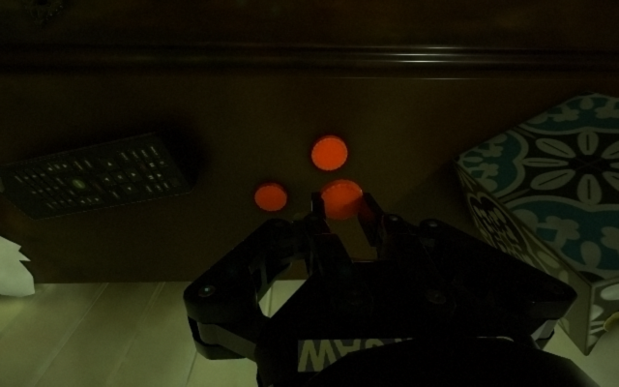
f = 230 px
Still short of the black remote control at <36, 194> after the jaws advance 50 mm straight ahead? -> No.
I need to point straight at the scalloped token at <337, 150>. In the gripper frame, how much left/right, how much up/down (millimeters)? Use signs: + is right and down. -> [4, -30]
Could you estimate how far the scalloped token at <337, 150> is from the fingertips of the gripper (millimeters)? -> 57
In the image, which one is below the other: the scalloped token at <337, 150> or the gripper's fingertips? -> The gripper's fingertips.
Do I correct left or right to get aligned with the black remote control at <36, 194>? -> left
